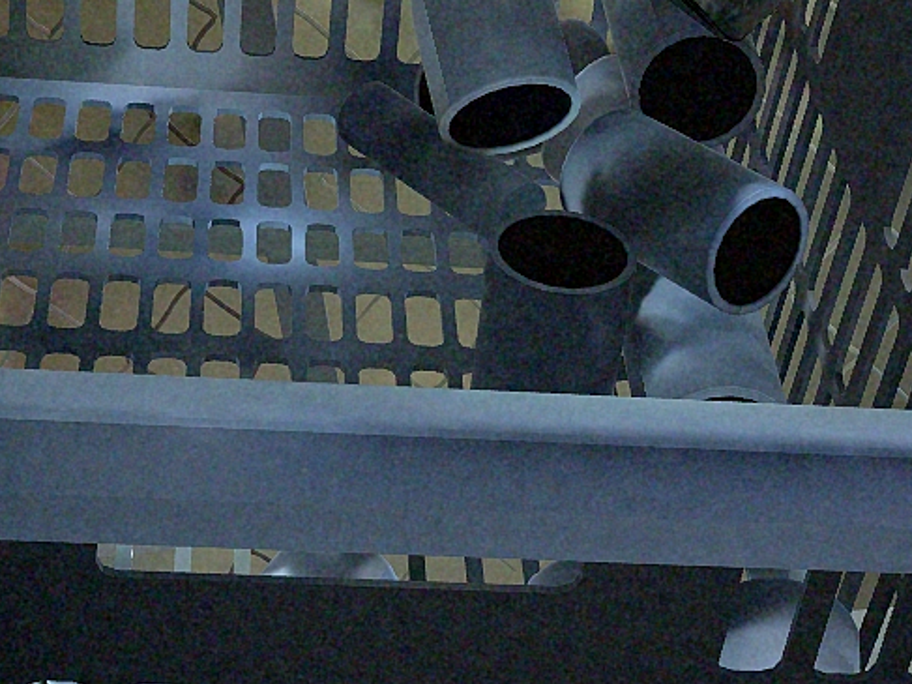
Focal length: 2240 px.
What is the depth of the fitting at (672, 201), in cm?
64.8
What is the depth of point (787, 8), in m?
0.664
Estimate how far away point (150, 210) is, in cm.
72.0
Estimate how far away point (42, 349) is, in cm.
65.3
